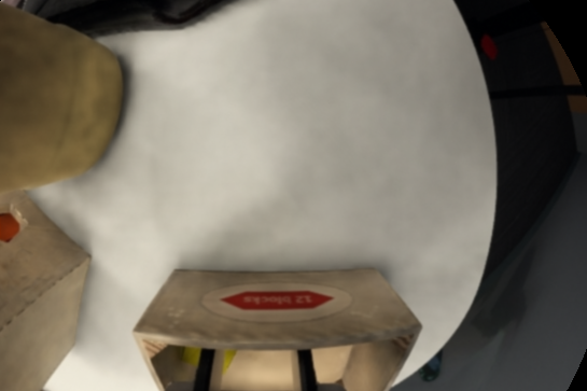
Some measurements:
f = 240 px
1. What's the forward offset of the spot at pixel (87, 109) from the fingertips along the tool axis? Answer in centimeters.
3.0 cm
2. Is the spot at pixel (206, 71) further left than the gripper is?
yes
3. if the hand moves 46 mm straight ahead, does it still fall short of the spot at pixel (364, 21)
yes
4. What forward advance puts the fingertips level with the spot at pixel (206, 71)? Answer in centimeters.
6.6 cm
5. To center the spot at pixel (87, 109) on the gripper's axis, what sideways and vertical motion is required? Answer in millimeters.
left by 80 mm, up by 109 mm
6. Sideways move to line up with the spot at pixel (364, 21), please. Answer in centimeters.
right by 6.3 cm
